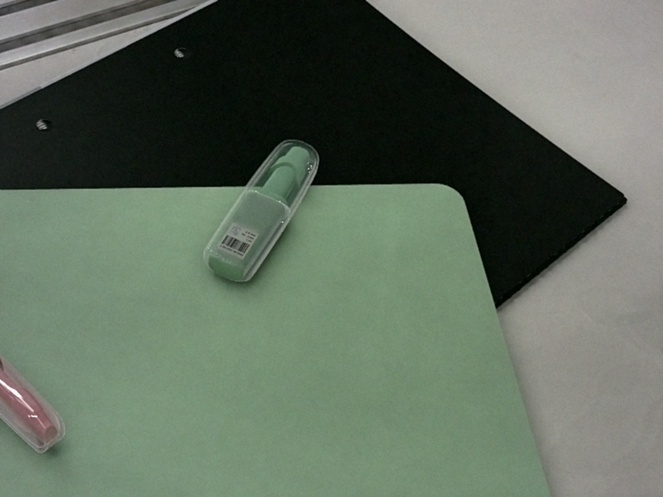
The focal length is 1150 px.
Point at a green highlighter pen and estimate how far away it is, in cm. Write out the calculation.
Pixel: (240, 244)
Opposite edges: (222, 220), (269, 251)
Size in the image = √((269 − 222)² + (251 − 220)²) = 56 px
Physical size ≈ 2.5 cm
Depth = focal length × physical size / size in the image = 1150 × 2.5 / 56 = 51.3 cm
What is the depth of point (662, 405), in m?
0.509
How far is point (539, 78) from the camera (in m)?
0.651
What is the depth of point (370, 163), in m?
0.581
